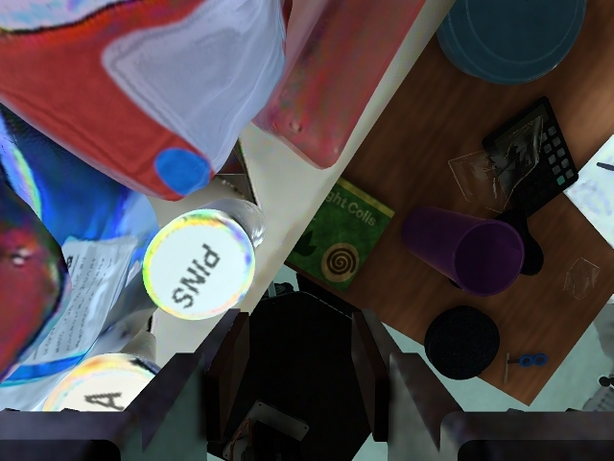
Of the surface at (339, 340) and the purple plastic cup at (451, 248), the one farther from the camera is the surface at (339, 340).
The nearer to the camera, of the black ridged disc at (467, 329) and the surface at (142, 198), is the surface at (142, 198).
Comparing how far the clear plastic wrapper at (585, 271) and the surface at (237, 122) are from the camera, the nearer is the surface at (237, 122).
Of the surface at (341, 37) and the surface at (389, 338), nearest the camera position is the surface at (389, 338).
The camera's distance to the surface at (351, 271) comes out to 595 mm.
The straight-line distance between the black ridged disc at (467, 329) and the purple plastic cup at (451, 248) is 244 mm.
